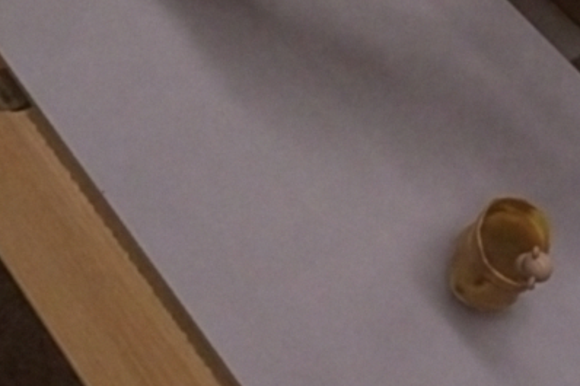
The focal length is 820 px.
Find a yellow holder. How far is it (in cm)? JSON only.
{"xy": [507, 251], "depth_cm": 77.7}
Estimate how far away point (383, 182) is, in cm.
79.3
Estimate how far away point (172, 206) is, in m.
0.742
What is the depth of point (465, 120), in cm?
84.6
